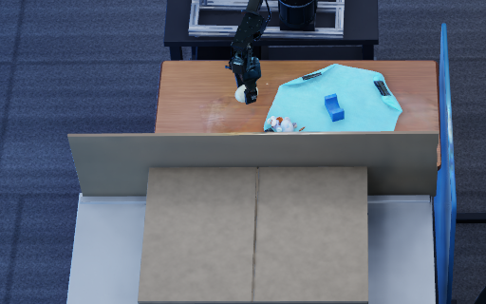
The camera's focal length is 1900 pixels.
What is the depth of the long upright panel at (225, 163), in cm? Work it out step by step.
Physical size ≈ 82.7 cm
Edge pixels: (74, 163), (436, 163)
Apparent size = 436 - 74 = 362 px
Distance from the camera = focal length · physical size / apparent size = 1900 · 82.7 / 362 = 434.1 cm
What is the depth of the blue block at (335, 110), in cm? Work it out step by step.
Physical size ≈ 6.6 cm
Edge pixels: (328, 95), (340, 119)
Apparent size = √((340 - 328)² + (119 - 95)²) = 27 px
Distance from the camera = focal length · physical size / apparent size = 1900 · 6.6 / 27 = 464.4 cm
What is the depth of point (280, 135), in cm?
423.0
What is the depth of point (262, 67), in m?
4.580
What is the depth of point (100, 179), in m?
4.415
